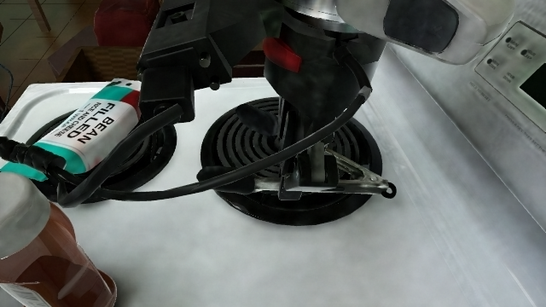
which one is more distant the spot at (393, 130) or the spot at (267, 4) the spot at (393, 130)
what is distance of the spot at (534, 191) to the camera ~235 millimeters
Between the spot at (393, 130) and the spot at (201, 224), how far is it? ~305 millimeters
Find the distance between the spot at (201, 224) and the camera. ~353 millimeters
Identify whichever of the spot at (315, 179) and the spot at (154, 33) lies farther from the camera. the spot at (315, 179)
What's the z-distance of the spot at (356, 204) from the camera? ~375 millimeters
